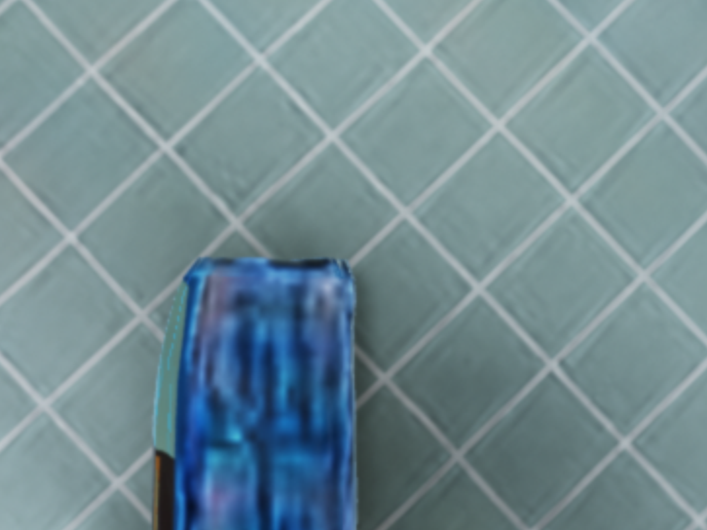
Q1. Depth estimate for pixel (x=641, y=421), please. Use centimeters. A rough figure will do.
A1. Approximately 17 cm.

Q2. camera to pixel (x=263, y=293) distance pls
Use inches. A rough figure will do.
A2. Somewhere near 5 in.

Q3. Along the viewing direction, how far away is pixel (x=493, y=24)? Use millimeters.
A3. Looks like 183 mm.

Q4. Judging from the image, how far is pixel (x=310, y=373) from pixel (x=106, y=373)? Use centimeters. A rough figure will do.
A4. Approximately 8 cm.

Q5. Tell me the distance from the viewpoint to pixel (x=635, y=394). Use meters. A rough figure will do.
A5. 0.18 m.

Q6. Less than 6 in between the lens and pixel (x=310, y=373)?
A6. yes

